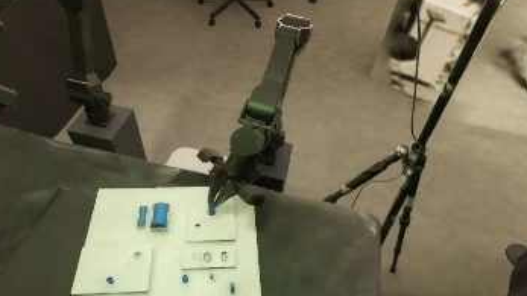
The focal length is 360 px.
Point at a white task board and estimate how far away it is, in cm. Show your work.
Location: (143, 248)
Edges: (75, 273), (257, 263)
Apparent span = sqrt((257 - 75)**2 + (273 - 263)**2) = 182 px
Real span ~ 38.1 cm
Distance = focal length * real span / apparent span = 360 * 38.1 / 182 = 75.4 cm
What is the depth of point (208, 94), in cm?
231.1
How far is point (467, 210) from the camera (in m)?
1.84
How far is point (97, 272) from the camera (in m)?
0.74
